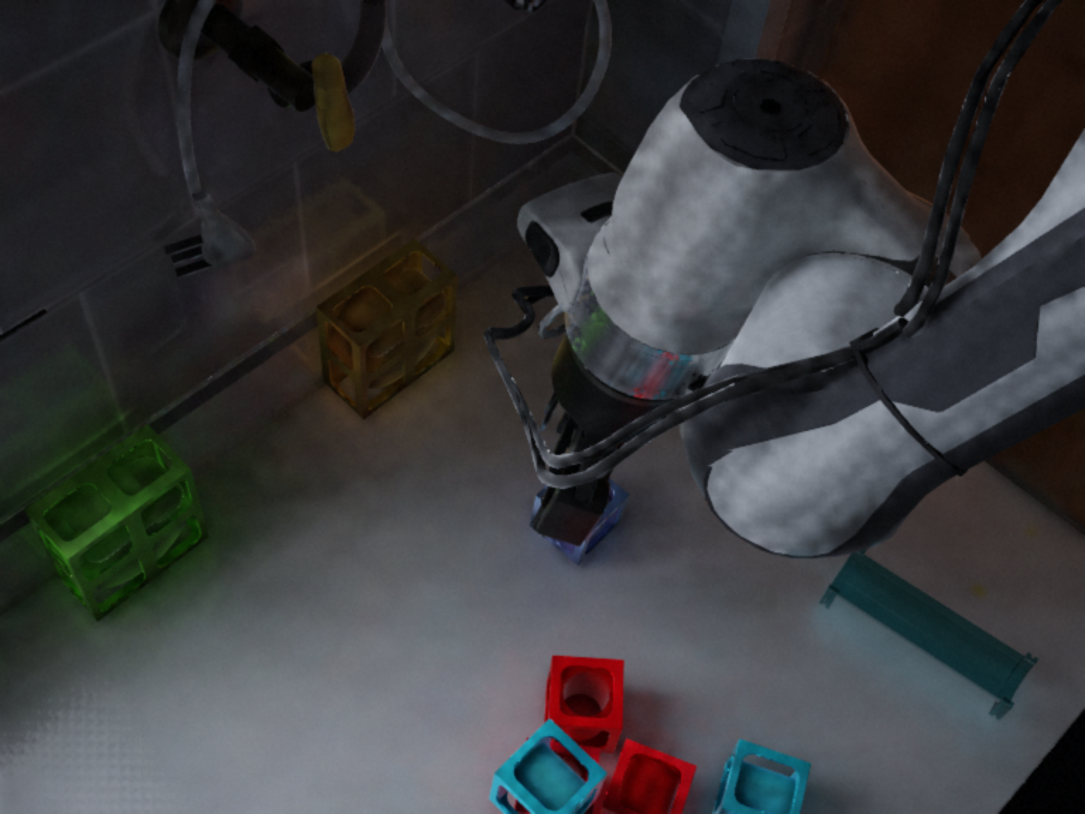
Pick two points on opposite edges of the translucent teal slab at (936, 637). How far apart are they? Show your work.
True size ≈ 13.6 cm
Edge pixels: (836, 575), (1017, 688)
Size in the image = √((1017 − 836)² + (688 − 575)²) = 213 px
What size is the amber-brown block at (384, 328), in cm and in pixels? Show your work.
True size ≈ 12.4 cm
Edge pixels: (323, 375), (456, 274)
Size in the image = √((456 − 323)² + (375 − 274)²) = 167 px
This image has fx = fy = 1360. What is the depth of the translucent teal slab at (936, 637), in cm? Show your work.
Distance = focal length × true size / size in the image = 1360 × 13.6 / 213 = 86.8 cm
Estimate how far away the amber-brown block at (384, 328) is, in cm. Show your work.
Distance = focal length × true size / size in the image = 1360 × 12.4 / 167 = 101.0 cm
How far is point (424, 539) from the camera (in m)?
0.928
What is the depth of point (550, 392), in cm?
100.2
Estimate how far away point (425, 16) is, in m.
0.824
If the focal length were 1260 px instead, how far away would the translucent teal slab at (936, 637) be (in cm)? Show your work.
Distance = focal length × true size / size in the image = 1260 × 13.6 / 213 = 80.5 cm
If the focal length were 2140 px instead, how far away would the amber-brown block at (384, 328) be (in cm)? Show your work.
Distance = focal length × true size / size in the image = 2140 × 12.4 / 167 = 158.9 cm
